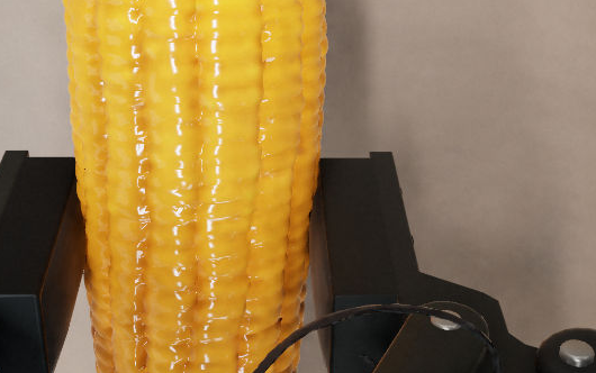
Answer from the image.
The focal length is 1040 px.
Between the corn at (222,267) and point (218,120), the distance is 2.7 centimeters.
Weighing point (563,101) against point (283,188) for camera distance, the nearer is point (283,188).
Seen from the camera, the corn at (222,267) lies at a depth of 17.9 centimeters.
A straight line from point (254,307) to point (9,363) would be 4.3 centimeters long.
